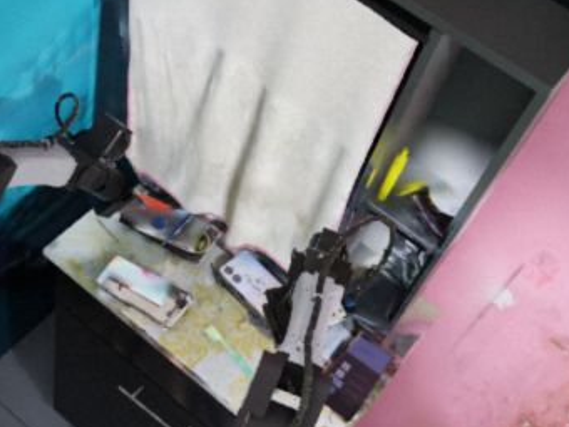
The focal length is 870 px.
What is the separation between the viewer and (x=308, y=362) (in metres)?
1.04

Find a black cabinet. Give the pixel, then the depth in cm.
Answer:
[171,374], 154.3 cm

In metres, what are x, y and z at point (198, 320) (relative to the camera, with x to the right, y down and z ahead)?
(-0.154, 0.191, 1.539)

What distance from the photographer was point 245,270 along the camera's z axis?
5.272 ft

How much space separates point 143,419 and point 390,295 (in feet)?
1.89

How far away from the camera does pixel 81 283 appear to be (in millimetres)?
1539

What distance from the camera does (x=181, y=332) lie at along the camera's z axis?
59.74 inches

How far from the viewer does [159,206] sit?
165.8cm

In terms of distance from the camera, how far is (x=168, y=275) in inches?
62.16

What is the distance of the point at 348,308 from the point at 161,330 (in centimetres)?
33.7

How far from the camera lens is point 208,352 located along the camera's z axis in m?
1.51

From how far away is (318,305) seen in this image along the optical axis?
1.13 metres

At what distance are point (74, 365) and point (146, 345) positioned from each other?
0.36m

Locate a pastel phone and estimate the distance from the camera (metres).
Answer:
[240,285], 1.585 metres

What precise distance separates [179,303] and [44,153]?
16.29 inches

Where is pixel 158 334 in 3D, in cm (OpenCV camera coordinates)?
(-22.1, 21.1, 150.5)
